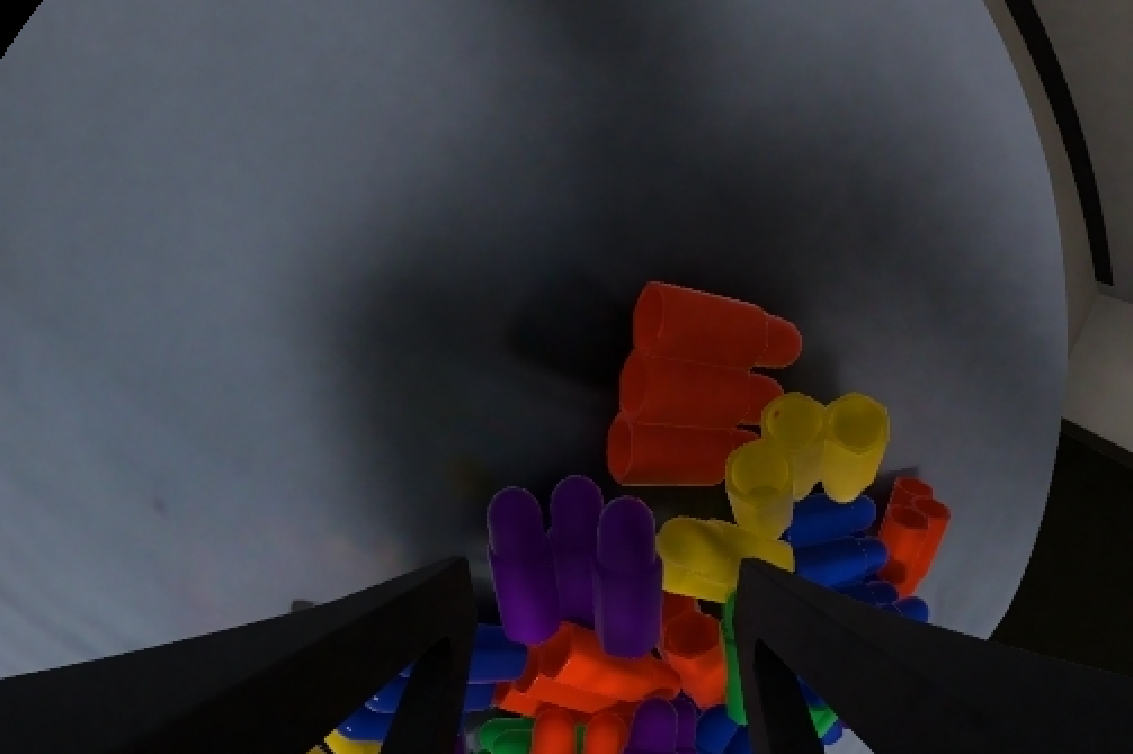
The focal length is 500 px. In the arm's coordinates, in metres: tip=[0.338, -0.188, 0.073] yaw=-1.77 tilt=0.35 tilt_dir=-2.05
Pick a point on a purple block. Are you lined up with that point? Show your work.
Purple block: at (530, 566)
Spot straight below the gripper: (567, 518)
Offset right in the picture ≈ -0.009 m
Offset up in the picture ≈ -0.009 m
Picture right, in the arm's axes = (cos(yaw), sin(yaw)) = (cos(-1.77), sin(-1.77)) = (-0.198, -0.980)
Picture up, in the arm's axes = (-sin(yaw), cos(yaw)) = (0.980, -0.198)
Move = offset right · picture right + offset up · picture up = -0.009 · (-0.198, -0.980) + (-0.009) · (0.980, -0.198) = (-0.007, 0.011) m
New position = tip + move = (0.338, -0.188) + (-0.007, 0.011) = (0.331, -0.177) m
Length of the move = √((-0.007)² + 0.011²) = 0.013 m
Lined up (within 0.02 m)? 0.013 < 0.02, so yes
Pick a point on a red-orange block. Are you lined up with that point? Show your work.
Red-orange block: at (694, 377)
Spot straight below the gripper: (567, 518)
Offset right in the picture ≈ 0.027 m
Offset up in the picture ≈ 0.028 m
Picture right, in the arm's axes = (cos(yaw), sin(yaw)) = (cos(-1.77), sin(-1.77)) = (-0.198, -0.980)
Picture up, in the arm's axes = (-sin(yaw), cos(yaw)) = (0.980, -0.198)
Move = offset right · picture right + offset up · picture up = 0.027 · (-0.198, -0.980) + 0.028 · (0.980, -0.198) = (0.022, -0.032) m
New position = tip + move = (0.338, -0.188) + (0.022, -0.032) = (0.360, -0.220) m
Length of the move = √(0.022² + (-0.032)²) = 0.039 m
Lined up (within 0.02 m)? 0.039 ≥ 0.02, so no
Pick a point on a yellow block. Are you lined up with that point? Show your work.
Yellow block: at (832, 437)
Spot straight below the gripper: (567, 518)
Offset right in the picture ≈ 0.054 m
Offset up in the picture ≈ 0.017 m
Picture right, in the arm's axes = (cos(yaw), sin(yaw)) = (cos(-1.77), sin(-1.77)) = (-0.198, -0.980)
Picture up, in the arm's axes = (-sin(yaw), cos(yaw)) = (0.980, -0.198)
Move = offset right · picture right + offset up · picture up = 0.054 · (-0.198, -0.980) + 0.017 · (0.980, -0.198) = (0.006, -0.056) m
New position = tip + move = (0.338, -0.188) + (0.006, -0.056) = (0.344, -0.244) m
Length of the move = √(0.006² + (-0.056)²) = 0.056 m
Lined up (within 0.02 m)? 0.056 ≥ 0.02, so no
